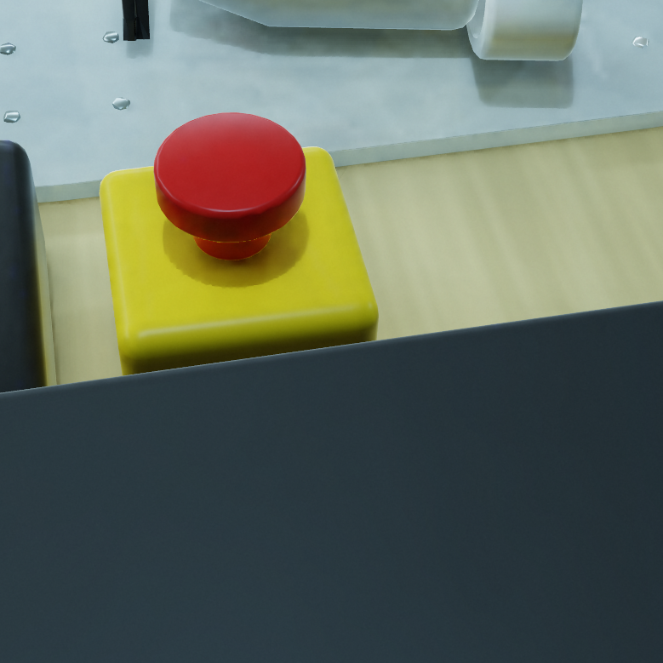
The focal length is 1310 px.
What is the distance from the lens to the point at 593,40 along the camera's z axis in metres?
0.502

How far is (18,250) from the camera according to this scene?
366mm

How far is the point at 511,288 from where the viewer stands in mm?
431

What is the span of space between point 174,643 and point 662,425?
0.114m

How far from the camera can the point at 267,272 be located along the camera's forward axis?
352 mm

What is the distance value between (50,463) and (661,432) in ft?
0.427

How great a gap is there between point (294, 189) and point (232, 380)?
65 millimetres

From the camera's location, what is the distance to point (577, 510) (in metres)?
0.273

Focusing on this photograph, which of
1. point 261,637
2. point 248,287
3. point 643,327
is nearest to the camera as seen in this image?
point 261,637

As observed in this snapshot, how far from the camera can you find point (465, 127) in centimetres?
46.8

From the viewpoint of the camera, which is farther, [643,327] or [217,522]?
[643,327]

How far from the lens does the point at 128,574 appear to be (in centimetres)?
26.0

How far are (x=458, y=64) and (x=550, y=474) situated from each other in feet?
0.819

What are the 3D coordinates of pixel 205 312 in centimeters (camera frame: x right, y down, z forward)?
(-3.3, -0.5, 34.2)

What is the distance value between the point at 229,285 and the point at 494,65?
0.190 meters

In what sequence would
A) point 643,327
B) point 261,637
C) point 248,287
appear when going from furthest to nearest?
point 248,287
point 643,327
point 261,637

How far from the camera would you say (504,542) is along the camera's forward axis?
267 millimetres

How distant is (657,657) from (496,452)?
0.052 meters

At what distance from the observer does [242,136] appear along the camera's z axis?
342 millimetres

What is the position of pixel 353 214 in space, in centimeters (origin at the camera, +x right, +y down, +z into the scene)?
(0.8, -4.1, 45.1)

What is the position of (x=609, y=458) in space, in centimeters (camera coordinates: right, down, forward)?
(5.8, 2.6, 28.1)

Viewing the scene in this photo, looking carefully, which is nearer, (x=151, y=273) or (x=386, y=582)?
(x=386, y=582)
